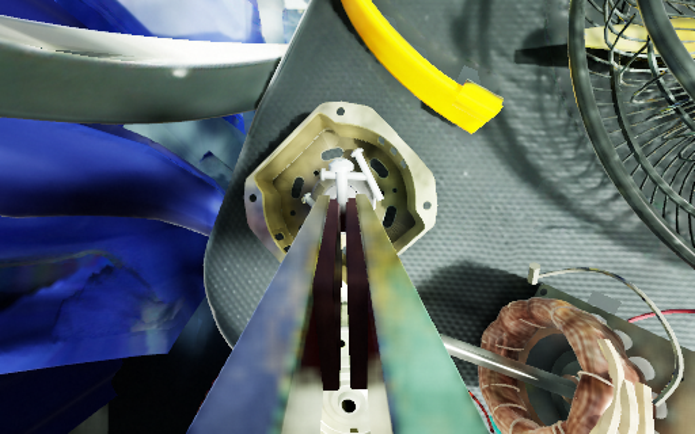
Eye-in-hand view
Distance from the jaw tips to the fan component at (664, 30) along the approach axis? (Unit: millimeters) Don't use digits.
Thirteen millimetres.
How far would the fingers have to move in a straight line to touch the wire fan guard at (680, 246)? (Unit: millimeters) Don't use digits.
One hundred forty-six millimetres.
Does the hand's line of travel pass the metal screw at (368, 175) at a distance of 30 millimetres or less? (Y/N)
Y.
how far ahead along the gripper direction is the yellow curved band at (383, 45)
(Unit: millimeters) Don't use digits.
Ninety-six millimetres.
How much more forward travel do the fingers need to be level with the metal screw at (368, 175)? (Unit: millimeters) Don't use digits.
Seventy-three millimetres.
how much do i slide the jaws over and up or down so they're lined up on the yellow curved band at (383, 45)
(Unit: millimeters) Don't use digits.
Right by twenty-four millimetres and up by seventy-seven millimetres.
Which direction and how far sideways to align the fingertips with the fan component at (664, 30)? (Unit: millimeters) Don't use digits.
Right by ninety-three millimetres.
